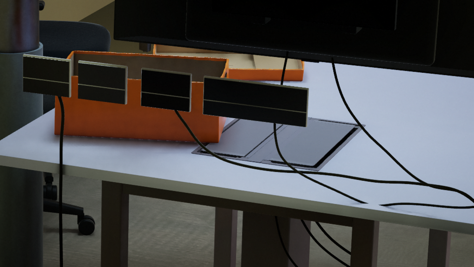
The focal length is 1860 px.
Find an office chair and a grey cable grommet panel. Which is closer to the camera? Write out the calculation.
Office chair: pixel (86, 229), depth ≈ 587.4 cm
Grey cable grommet panel: pixel (264, 149), depth ≈ 438.2 cm
Depths: 438.2 < 587.4
Answer: grey cable grommet panel
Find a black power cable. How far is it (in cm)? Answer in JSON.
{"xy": [445, 187], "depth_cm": 394.3}
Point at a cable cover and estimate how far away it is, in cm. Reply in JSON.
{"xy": [296, 149], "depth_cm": 438.6}
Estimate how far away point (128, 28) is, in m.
4.147
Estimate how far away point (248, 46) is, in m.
4.049
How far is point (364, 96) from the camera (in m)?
4.861
